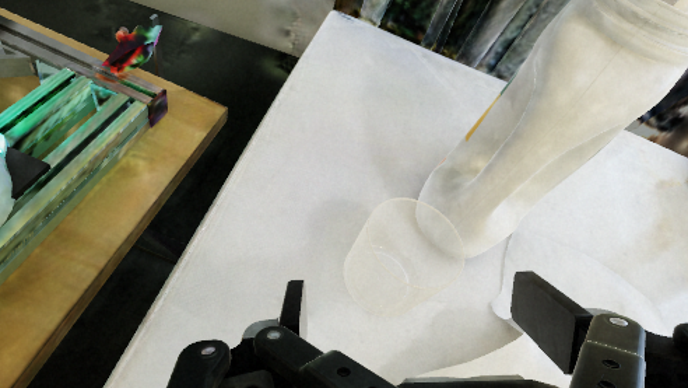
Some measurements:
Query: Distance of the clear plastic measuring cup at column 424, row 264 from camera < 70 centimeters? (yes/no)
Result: yes
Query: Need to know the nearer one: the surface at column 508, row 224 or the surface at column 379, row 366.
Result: surface at column 379, row 366
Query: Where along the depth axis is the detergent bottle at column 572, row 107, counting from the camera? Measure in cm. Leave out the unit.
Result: 22
